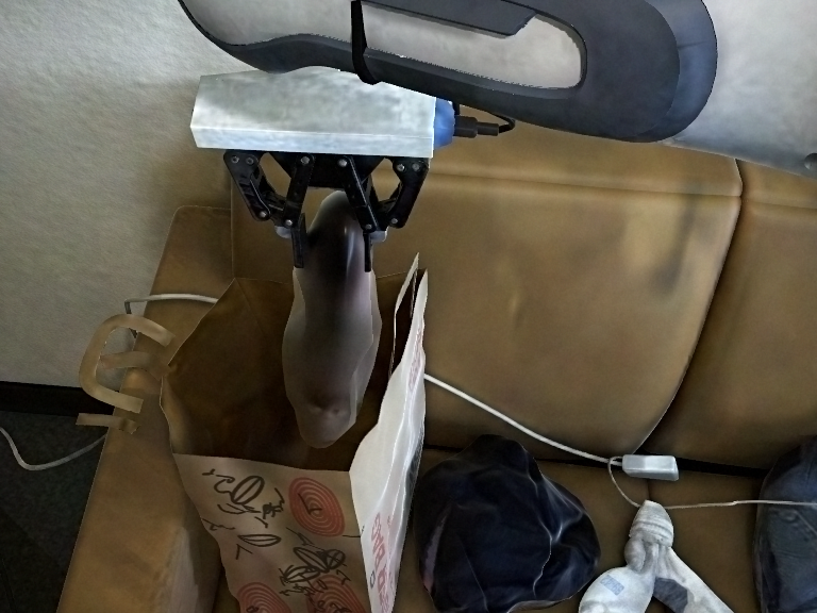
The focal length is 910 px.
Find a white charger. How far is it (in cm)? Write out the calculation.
Location: (649, 463)
Edge pixels: (621, 466), (677, 468)
Size in pixels = sqrt((677 - 621)^2 + (468 - 466)^2) = 56 px
Actual size: about 7.7 cm
Depth = focal length * actual size / size in pixels = 910 * 7.7 / 56 = 125.1 cm
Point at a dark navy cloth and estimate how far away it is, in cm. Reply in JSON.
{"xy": [464, 532], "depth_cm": 106.5}
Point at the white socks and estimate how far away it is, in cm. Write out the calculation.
Location: (651, 526)
Edge pixels: (656, 502), (656, 597)
Size in pixels = 597 - 502 = 95 px
Actual size: about 13.0 cm
Depth = focal length * actual size / size in pixels = 910 * 13.0 / 95 = 124.5 cm
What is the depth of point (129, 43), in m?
1.063
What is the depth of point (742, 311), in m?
1.105
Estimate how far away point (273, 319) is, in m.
1.024
